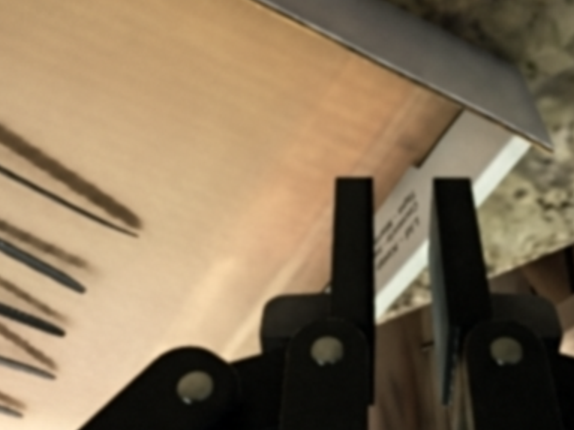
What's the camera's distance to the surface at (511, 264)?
11.4 in

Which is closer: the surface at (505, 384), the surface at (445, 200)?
the surface at (505, 384)

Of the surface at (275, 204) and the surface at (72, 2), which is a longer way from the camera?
the surface at (275, 204)

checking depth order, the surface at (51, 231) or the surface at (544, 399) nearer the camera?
the surface at (544, 399)

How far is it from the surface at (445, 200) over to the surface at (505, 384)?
1.7 in

